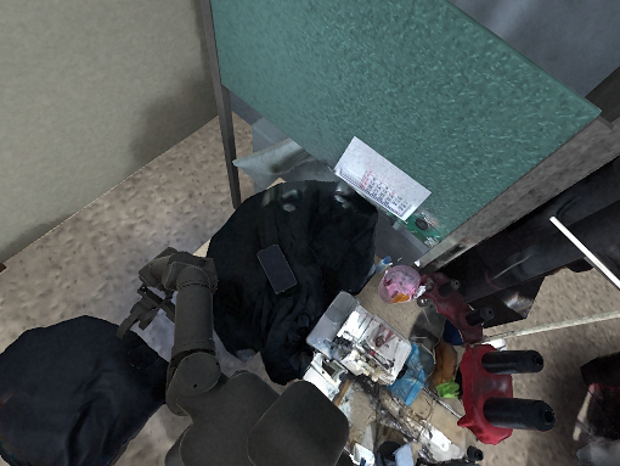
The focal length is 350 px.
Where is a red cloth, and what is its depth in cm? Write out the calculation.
Location: (485, 387)
Edge pixels: (463, 394), (513, 394)
Apparent span = 513 − 463 = 50 px
Physical span ≈ 15.6 cm
Depth = focal length × physical span ÷ apparent span = 350 × 15.6 ÷ 50 = 109.2 cm
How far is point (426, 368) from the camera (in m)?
1.235
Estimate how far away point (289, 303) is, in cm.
114.0
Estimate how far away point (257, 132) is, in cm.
155.9
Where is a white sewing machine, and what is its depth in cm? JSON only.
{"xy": [348, 341], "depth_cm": 105.1}
